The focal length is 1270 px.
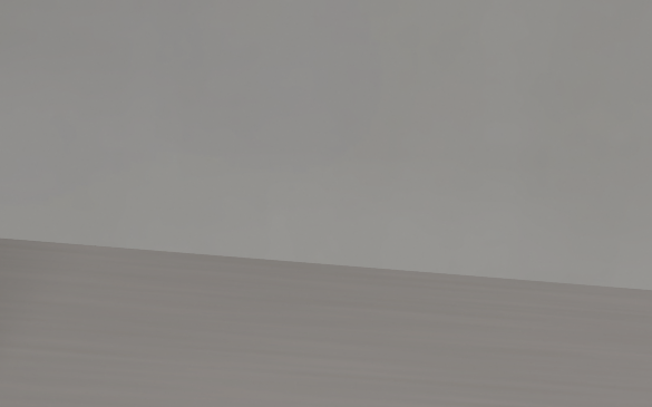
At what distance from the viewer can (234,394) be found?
2.926ft

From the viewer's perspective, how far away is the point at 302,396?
89.7 cm

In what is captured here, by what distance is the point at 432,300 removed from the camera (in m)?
1.122

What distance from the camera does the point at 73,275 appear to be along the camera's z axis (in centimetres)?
110.5

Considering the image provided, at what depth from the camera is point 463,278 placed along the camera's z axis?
1191mm

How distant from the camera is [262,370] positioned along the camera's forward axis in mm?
936

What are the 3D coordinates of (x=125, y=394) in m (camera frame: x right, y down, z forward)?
(-0.137, 0.131, 0.877)

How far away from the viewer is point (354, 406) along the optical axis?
0.888 m

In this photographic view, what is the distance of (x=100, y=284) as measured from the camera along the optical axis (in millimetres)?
1089

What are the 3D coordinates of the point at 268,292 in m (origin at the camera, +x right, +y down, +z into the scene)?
(-0.050, 0.077, 1.105)

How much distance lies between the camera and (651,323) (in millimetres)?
1109
